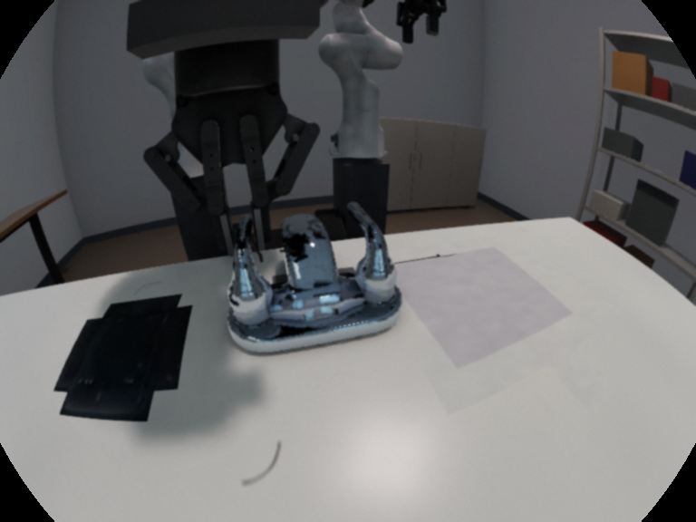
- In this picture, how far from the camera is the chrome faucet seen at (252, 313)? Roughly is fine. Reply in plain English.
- Around 18 cm.
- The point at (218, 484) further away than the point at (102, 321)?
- no
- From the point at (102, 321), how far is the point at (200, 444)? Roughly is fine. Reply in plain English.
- Roughly 18 cm in a straight line.
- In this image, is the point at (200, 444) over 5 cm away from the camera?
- yes
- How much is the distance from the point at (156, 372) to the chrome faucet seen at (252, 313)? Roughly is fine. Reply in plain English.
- I'd say 9 cm.
